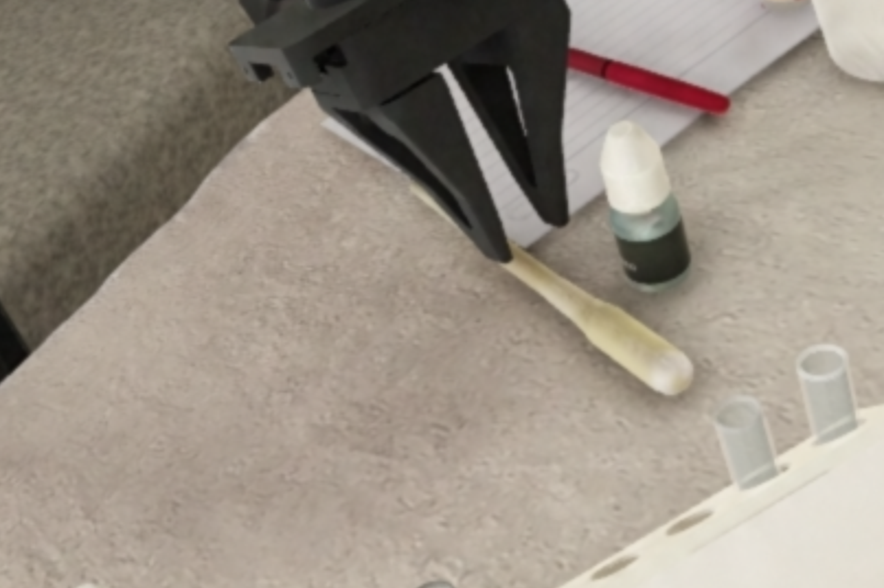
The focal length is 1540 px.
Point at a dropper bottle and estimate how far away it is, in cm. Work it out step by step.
Position in the image: (659, 259)
Opposite edges: (618, 255), (686, 236)
Span in pixels = sqrt((686 - 618)^2 + (255 - 236)^2) = 71 px
Real span: about 2.2 cm
Depth = focal length * real span / span in pixels = 1540 * 2.2 / 71 = 47.7 cm
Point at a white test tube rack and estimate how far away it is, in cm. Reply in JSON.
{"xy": [808, 573], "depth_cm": 36.3}
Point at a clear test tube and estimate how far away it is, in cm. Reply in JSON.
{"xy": [735, 433], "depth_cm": 35.3}
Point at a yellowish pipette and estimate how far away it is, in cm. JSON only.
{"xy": [630, 334], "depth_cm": 46.6}
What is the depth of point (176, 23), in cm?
153.7
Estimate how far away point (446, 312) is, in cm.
52.5
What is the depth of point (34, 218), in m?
1.374
